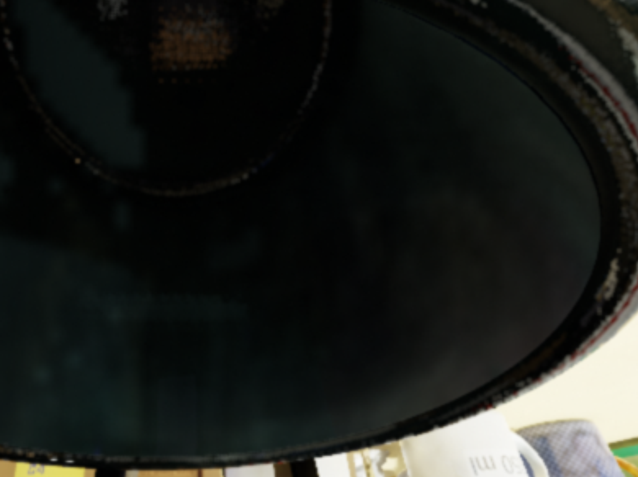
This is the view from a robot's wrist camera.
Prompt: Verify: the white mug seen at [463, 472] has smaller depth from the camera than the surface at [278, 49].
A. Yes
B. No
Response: B.

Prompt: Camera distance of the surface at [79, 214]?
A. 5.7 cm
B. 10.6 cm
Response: B.

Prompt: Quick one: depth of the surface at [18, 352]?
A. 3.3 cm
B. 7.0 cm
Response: B.

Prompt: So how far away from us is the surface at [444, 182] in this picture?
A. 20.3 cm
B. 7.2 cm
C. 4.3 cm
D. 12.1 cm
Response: B.

